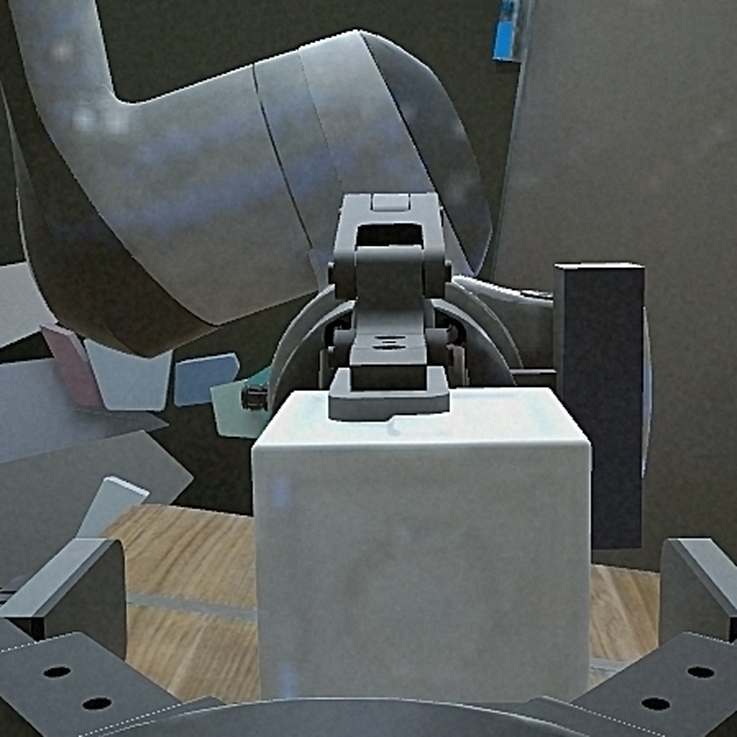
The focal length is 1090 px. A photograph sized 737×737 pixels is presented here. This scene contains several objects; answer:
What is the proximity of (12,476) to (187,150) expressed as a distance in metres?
1.455

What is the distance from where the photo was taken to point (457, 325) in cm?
32.1

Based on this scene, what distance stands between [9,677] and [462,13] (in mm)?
1984

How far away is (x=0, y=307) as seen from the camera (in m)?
1.974

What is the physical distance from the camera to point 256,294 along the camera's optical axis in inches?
17.19

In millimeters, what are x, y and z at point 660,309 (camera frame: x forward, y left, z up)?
(2038, -554, 112)

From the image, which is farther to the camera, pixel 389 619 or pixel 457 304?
pixel 457 304

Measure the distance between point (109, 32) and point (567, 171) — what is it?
0.876 m

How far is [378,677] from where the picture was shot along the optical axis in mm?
174

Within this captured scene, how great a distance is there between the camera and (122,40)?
199.4cm

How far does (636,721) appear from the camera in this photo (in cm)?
9.3

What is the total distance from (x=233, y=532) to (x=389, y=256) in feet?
2.167

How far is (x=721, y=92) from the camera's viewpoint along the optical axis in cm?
197.9

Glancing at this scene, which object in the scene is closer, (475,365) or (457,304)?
(475,365)

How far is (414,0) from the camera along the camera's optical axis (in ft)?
6.433

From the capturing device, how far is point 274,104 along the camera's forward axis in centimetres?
41.1

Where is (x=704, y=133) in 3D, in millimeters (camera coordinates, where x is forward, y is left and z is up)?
(1990, -624, 436)

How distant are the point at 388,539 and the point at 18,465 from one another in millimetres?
1681

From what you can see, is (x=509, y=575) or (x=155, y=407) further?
(x=155, y=407)

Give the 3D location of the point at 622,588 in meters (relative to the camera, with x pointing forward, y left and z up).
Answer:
(0.848, -0.200, -0.173)

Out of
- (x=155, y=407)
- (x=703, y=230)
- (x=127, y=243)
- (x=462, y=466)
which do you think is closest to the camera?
(x=462, y=466)

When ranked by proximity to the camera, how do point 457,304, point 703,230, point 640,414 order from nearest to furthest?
point 640,414, point 457,304, point 703,230

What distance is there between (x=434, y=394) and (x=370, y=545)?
0.111ft
